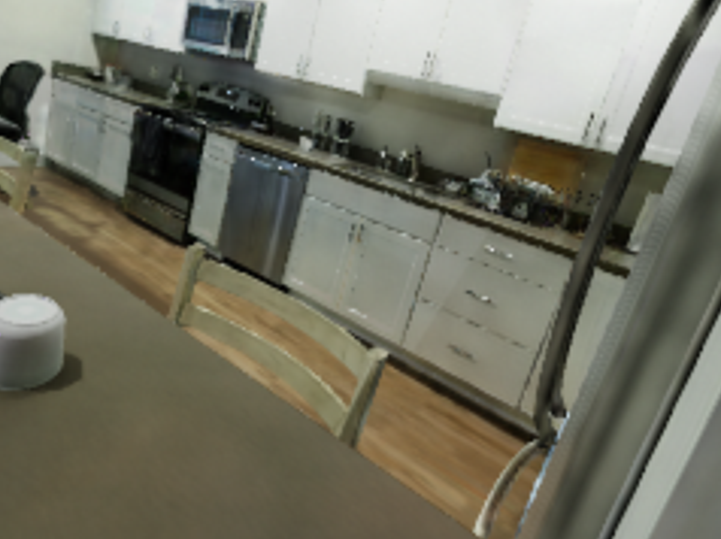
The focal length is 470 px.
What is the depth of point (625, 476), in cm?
47.2
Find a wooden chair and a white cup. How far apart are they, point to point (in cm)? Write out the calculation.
Wooden chair: at (310, 383), depth ~ 83.2 cm
White cup: at (19, 355), depth ~ 50.0 cm
Gap in the image plane ~ 34.4 cm
Depth gap = 83.2 - 50.0 = 33.2 cm
Total distance = sqrt(gap in the image plane**2 + depth gap**2) = sqrt(34.4**2 + 33.2**2) = 47.8 cm
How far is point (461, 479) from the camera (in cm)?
184.7
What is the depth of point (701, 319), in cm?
43.2
